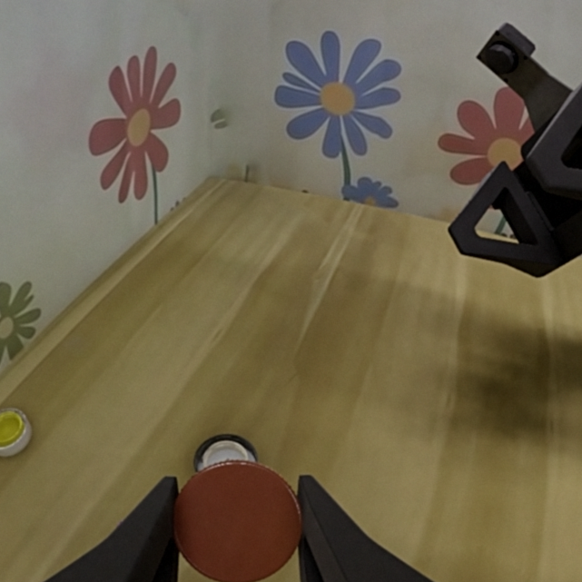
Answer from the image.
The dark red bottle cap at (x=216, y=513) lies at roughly 9 cm from the camera.
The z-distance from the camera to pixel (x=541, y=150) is 16 cm.
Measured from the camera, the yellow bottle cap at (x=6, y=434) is 31 cm away.
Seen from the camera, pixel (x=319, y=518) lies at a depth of 8 cm.
